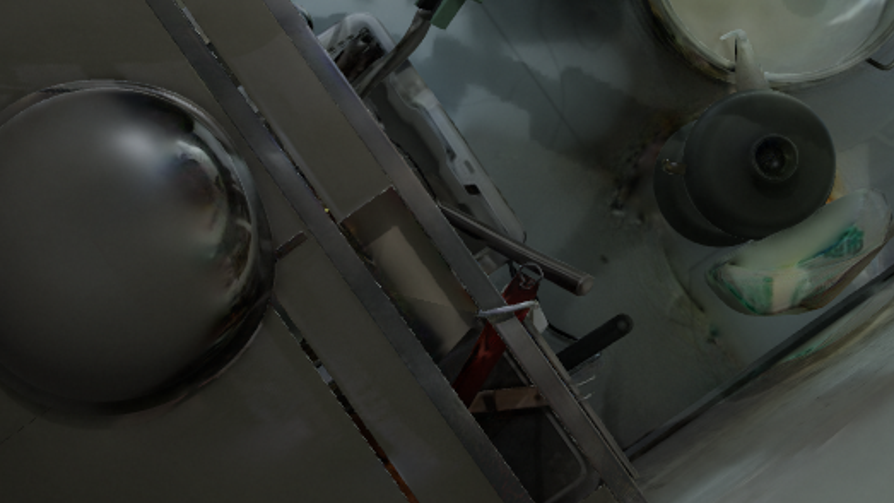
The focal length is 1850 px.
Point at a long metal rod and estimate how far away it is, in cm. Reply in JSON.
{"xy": [464, 221], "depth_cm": 223.2}
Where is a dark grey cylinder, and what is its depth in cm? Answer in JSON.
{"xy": [773, 159], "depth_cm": 251.1}
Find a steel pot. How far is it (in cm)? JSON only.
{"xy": [688, 43], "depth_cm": 285.9}
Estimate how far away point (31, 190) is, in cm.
188.6
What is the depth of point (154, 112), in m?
1.910
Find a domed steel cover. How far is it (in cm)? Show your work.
Position in the image: (38, 235)
Edges: (26, 96), (177, 398)
Size in the image = √((177 - 26)² + (398 - 96)²) = 338 px
Real size ≈ 35.9 cm
Depth = focal length × real size / size in the image = 1850 × 35.9 / 338 = 196.5 cm
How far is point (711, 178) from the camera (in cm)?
253.1
